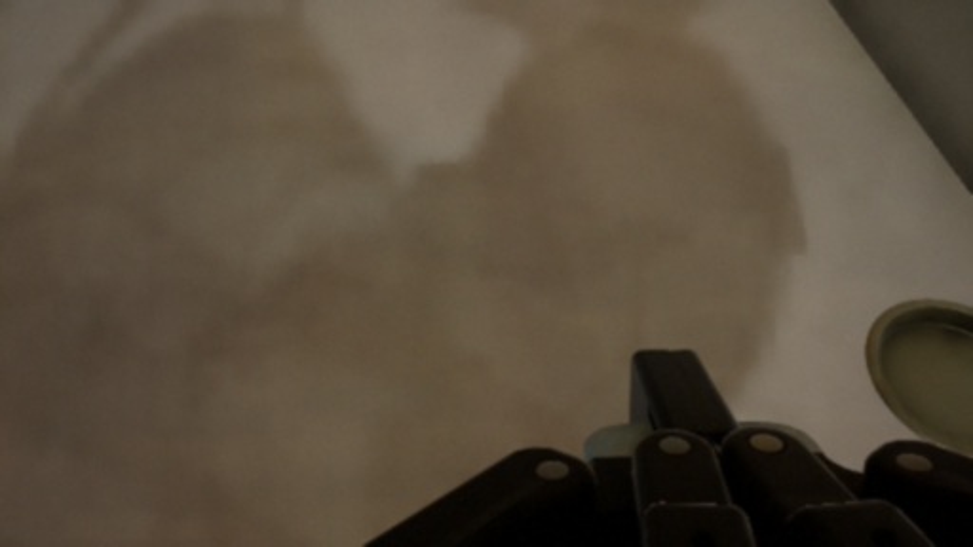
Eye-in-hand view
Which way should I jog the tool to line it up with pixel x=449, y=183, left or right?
Left.
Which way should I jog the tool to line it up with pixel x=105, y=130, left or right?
Left.
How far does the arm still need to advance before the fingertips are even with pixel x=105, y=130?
About 17.4 centimetres.
